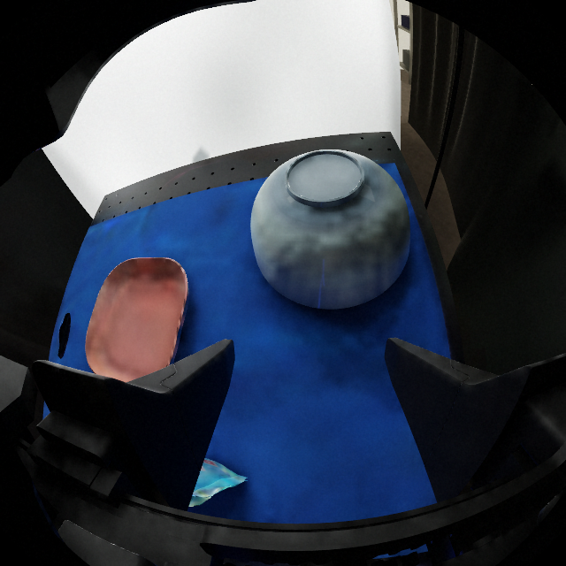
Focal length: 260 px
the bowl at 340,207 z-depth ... 6.3 in.
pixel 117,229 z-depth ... 12.7 in.
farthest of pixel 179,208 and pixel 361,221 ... Pixel 179,208.
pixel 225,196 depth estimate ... 11.4 in.
